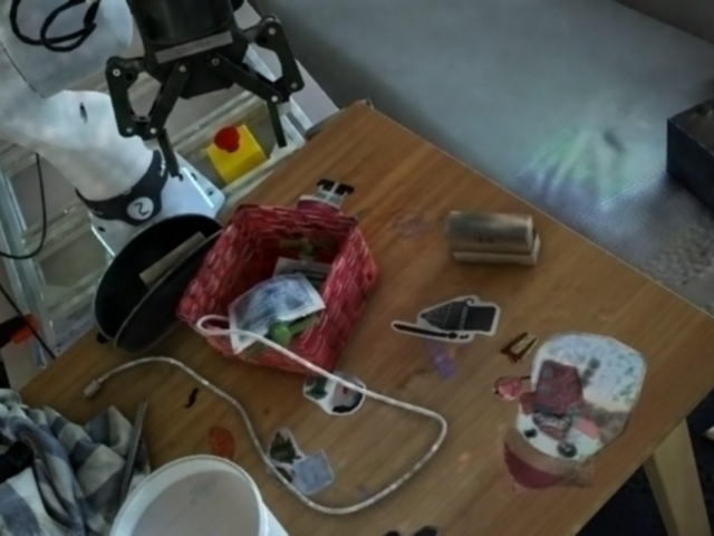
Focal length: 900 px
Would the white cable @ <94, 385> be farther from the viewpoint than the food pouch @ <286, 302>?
Yes
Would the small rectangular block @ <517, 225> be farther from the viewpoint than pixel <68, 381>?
No
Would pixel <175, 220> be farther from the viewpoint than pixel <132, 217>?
No
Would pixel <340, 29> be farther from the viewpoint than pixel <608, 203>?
Yes
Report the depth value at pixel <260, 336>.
69.5 cm
